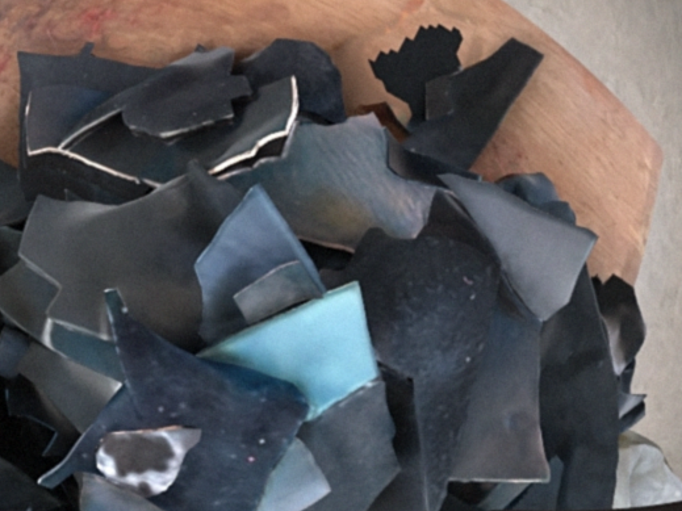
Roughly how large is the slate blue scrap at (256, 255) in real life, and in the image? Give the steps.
Real span ~ 2.5 cm
Edge pixels: (199, 283), (296, 237)
Span in pixels = sqrt((296 - 199)**2 + (283 - 237)**2) = 107 px
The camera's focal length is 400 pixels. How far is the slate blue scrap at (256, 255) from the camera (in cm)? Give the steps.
Depth = focal length * real span / span in pixels = 400 * 2.5 / 107 = 9.3 cm
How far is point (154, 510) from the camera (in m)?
0.093
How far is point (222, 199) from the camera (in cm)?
10.9
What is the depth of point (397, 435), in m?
0.116
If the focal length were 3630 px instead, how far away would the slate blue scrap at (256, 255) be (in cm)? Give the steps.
Depth = focal length * real span / span in pixels = 3630 * 2.5 / 107 = 84.8 cm
